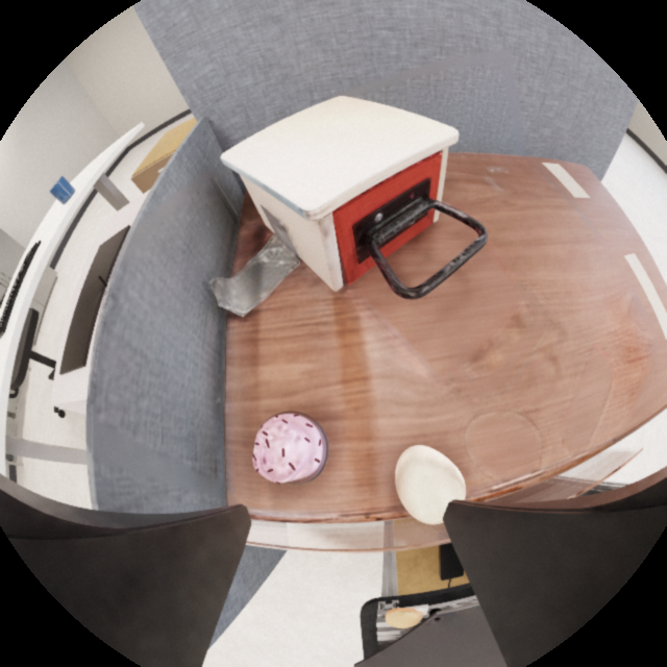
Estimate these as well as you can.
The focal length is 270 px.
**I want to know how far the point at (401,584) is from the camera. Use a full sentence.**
The camera's distance to the point at (401,584) comes out to 17.9 in.

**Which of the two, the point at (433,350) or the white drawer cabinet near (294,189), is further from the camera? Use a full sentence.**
Between the point at (433,350) and the white drawer cabinet near (294,189), the object deeper in the scene is the point at (433,350).

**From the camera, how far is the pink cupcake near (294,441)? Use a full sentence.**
The range from the camera to the pink cupcake near (294,441) is 5.5 in.

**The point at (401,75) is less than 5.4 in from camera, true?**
no

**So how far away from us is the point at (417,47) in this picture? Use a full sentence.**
The range from the camera to the point at (417,47) is 6.1 in.

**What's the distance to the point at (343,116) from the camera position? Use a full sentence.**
The point at (343,116) appears at a camera distance of 6.9 in.

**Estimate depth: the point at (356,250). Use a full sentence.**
In this image, the depth of the point at (356,250) is roughly 7.6 in.

